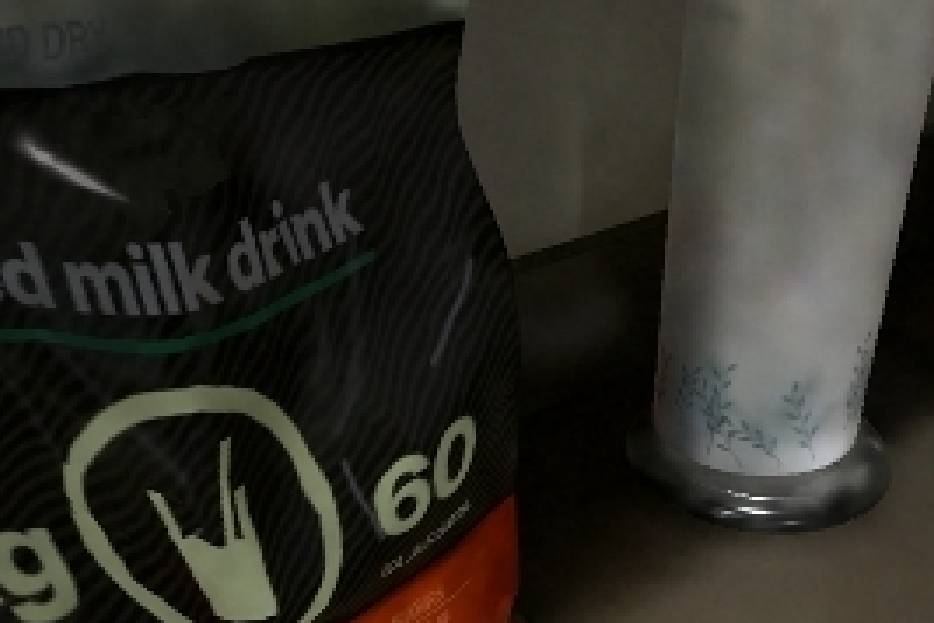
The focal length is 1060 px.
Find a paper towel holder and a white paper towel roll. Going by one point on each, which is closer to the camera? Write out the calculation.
Paper towel holder: at (855, 491), depth ≈ 60.7 cm
White paper towel roll: at (753, 208), depth ≈ 51.8 cm
Depths: 51.8 < 60.7
Closer: white paper towel roll
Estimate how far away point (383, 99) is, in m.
0.39
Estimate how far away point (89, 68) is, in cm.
32.4
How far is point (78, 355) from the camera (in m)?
0.33
